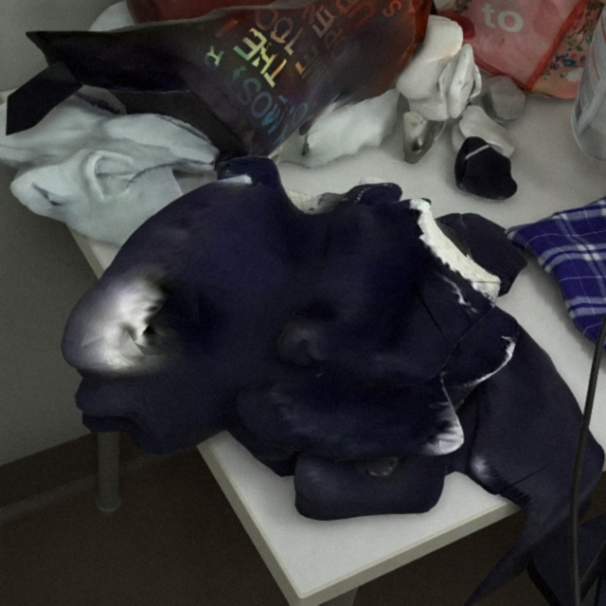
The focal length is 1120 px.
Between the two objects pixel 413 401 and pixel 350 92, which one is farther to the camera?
pixel 350 92

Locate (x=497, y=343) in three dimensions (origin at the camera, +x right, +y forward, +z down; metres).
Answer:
(0.194, 1.122, 0.040)

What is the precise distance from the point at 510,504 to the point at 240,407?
0.292m

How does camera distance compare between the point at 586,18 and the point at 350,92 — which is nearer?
the point at 350,92

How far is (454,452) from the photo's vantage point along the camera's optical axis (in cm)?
109.2

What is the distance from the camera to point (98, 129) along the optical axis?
1.230 m

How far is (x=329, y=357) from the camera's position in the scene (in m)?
0.993

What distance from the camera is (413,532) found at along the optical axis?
103.8 centimetres

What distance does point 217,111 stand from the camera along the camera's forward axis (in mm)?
1112

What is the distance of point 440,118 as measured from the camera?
135.4cm

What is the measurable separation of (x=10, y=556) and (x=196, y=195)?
1158mm

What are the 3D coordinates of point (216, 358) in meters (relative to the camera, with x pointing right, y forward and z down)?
(-0.078, 1.007, 0.050)

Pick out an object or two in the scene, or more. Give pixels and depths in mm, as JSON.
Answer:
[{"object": "navy garment", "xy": [265, 276], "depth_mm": 1068}, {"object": "black sock", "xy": [492, 179], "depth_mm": 1352}]

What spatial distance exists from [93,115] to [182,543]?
1033mm

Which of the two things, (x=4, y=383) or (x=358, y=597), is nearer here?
(x=4, y=383)

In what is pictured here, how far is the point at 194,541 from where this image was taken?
2.051m

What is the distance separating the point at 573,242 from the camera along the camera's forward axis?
1276mm

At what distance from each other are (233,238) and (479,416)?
29.5cm
